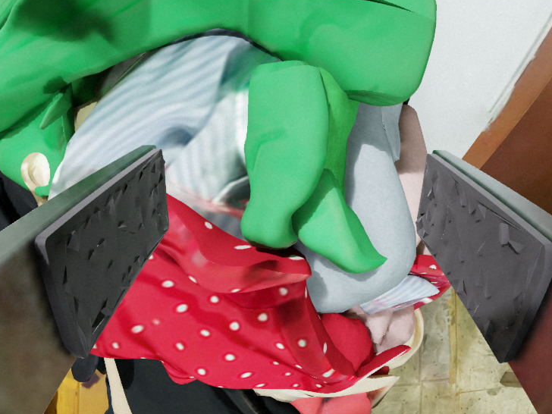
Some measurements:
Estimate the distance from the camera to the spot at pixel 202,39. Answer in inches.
6.6
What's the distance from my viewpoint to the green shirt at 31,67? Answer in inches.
5.9
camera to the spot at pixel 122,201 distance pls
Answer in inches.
2.7
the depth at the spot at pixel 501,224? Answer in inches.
2.0
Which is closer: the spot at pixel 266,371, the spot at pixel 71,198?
spot at pixel 71,198
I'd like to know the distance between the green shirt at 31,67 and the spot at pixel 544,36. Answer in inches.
17.2
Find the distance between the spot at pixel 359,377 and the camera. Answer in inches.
8.6
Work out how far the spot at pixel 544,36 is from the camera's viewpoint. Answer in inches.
11.1
